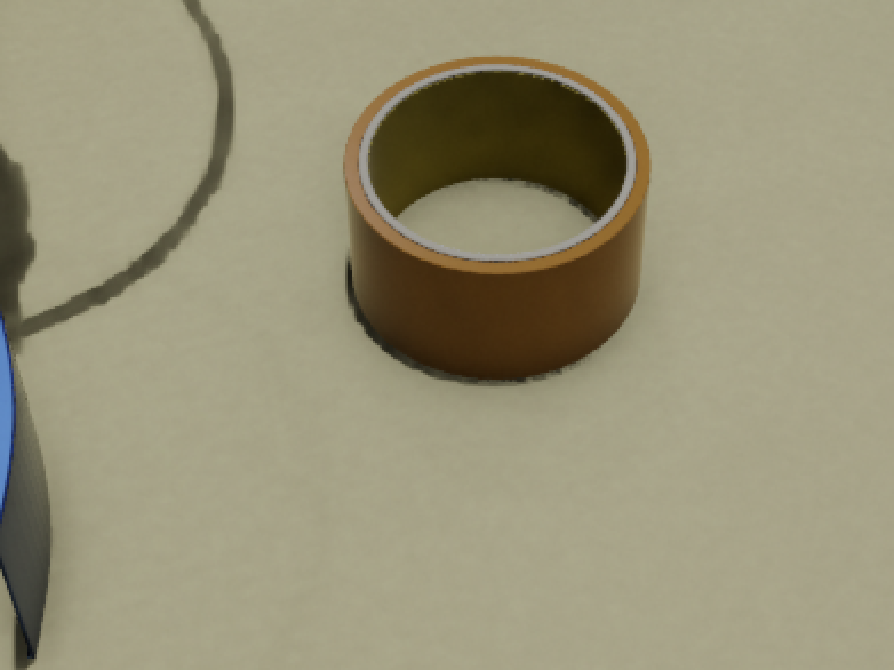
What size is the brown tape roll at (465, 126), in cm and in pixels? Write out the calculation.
True size ≈ 10.1 cm
Edges: (497, 57), (497, 379)
Size in the image = 379 − 57 = 322 px
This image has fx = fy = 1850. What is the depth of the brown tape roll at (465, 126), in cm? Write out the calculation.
Distance from the camera = focal length × true size / size in the image = 1850 × 10.1 / 322 = 58.0 cm
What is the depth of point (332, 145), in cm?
61.6
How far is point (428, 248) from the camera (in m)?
0.52
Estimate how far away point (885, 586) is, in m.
0.51
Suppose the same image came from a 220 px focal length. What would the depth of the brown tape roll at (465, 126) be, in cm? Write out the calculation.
Distance from the camera = focal length × true size / size in the image = 220 × 10.1 / 322 = 6.9 cm
